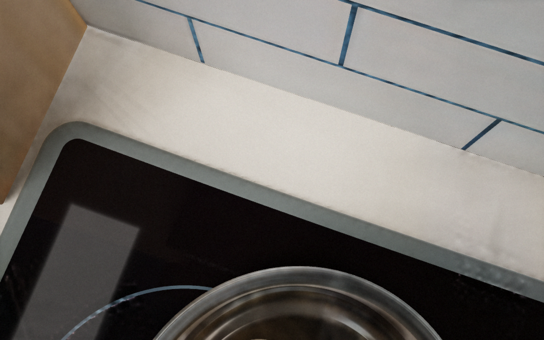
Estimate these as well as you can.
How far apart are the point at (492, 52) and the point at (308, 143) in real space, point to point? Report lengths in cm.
8.1 cm
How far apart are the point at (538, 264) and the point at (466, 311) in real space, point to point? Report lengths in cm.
3.1 cm
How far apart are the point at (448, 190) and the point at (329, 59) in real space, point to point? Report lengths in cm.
6.7 cm
